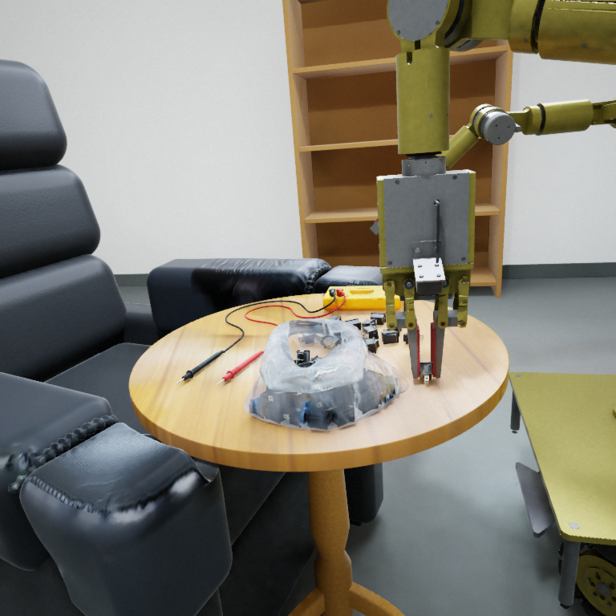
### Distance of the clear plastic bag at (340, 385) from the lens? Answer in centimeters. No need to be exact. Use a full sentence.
The clear plastic bag at (340, 385) appears at a camera distance of 45 centimeters.

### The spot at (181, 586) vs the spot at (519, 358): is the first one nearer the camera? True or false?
True.

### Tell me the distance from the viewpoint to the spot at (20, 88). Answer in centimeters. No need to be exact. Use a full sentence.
Judging by eye, the spot at (20, 88) is 101 centimeters from the camera.

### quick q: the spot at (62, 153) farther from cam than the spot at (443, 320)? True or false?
True.

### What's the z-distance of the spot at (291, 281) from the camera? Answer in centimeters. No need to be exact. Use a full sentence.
The range from the camera to the spot at (291, 281) is 95 centimeters.

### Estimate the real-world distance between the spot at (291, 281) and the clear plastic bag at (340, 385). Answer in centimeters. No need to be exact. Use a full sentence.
Measured in 3D, the distance from the spot at (291, 281) to the clear plastic bag at (340, 385) is 51 centimeters.

